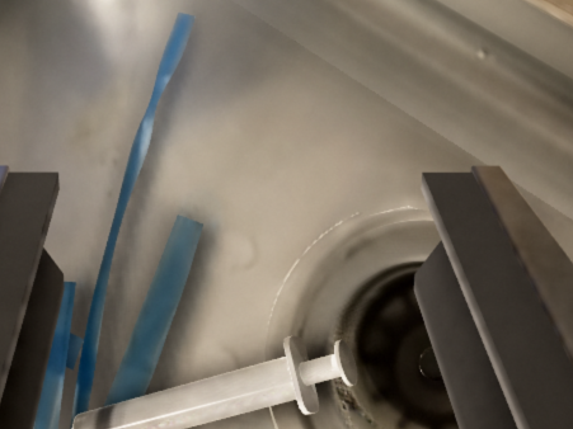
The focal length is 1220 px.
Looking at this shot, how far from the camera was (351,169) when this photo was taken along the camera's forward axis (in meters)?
0.442

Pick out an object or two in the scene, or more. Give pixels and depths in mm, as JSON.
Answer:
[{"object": "syringe", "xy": [240, 391], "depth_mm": 427}]

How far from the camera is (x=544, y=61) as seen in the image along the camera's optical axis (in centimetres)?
39.0

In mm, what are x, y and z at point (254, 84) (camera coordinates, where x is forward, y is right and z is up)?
(460, -12, 49)

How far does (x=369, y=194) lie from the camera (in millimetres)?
440

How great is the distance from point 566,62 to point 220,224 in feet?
0.503

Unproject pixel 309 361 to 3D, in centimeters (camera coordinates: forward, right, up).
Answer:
(42.6, 0.8, -5.1)

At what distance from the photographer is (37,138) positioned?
1.631 ft

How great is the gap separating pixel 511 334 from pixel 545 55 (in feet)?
0.808

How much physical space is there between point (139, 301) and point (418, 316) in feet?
0.351

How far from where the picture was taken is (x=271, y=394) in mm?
424

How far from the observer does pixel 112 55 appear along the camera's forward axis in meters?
0.488

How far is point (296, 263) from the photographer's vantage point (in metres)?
0.449

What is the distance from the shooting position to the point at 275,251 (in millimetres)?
452

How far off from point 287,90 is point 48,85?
10.8 centimetres
